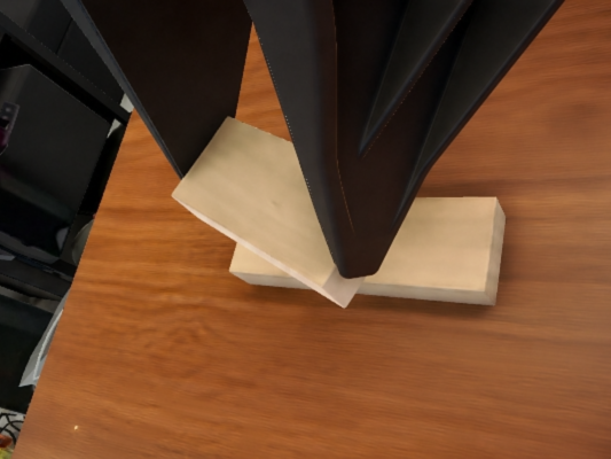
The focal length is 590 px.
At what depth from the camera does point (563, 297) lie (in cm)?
16.5

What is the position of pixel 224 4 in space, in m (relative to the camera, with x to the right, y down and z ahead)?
(-0.022, -0.060, 0.156)

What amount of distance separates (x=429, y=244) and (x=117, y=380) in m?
0.14

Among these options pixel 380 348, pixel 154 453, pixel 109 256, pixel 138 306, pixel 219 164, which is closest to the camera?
pixel 219 164

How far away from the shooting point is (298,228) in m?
0.14

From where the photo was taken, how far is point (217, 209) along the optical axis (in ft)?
0.51

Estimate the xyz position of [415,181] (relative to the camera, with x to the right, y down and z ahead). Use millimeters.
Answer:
(24, -10, 128)

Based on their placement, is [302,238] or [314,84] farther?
[302,238]

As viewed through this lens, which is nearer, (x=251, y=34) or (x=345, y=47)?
(x=345, y=47)

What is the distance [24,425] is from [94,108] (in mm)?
1298

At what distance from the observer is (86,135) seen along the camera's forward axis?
4.272 feet

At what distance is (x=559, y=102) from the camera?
0.622ft

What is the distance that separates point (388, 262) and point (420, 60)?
0.286 feet

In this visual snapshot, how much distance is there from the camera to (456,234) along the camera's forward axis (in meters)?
0.17

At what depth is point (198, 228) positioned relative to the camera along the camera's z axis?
244 mm

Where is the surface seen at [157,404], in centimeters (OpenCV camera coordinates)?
(-5.5, 6.5, 21.7)

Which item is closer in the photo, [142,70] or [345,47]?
[345,47]

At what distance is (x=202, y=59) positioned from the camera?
6.17 inches

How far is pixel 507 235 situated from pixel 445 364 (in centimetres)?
4.3

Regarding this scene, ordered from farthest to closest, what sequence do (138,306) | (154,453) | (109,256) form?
1. (109,256)
2. (138,306)
3. (154,453)

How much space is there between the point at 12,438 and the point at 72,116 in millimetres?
731

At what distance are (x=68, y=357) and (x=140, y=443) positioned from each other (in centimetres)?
6.0

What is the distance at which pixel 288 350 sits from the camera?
0.656ft
